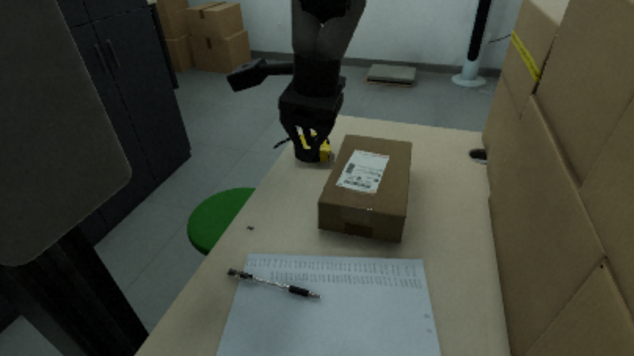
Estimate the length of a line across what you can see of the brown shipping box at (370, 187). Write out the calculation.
Real span: about 14.9 cm
Edges: (326, 182), (407, 193)
Apparent span = sqrt((407 - 326)^2 + (193 - 182)^2) = 82 px
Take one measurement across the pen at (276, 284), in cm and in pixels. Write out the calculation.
Real span: about 15.7 cm
Edges: (228, 271), (321, 297)
Apparent span = sqrt((321 - 228)^2 + (297 - 271)^2) = 97 px
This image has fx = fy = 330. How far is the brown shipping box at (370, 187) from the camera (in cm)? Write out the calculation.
Depth = focal length * real span / apparent span = 330 * 14.9 / 82 = 60.0 cm
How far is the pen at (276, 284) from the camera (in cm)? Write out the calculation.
Depth = focal length * real span / apparent span = 330 * 15.7 / 97 = 53.4 cm
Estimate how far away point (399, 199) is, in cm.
58.5
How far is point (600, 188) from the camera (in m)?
0.309
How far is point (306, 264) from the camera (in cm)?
56.1
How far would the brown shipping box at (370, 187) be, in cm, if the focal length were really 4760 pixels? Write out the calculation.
Depth = focal length * real span / apparent span = 4760 * 14.9 / 82 = 864.9 cm
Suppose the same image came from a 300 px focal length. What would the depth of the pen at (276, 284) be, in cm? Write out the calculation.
Depth = focal length * real span / apparent span = 300 * 15.7 / 97 = 48.6 cm
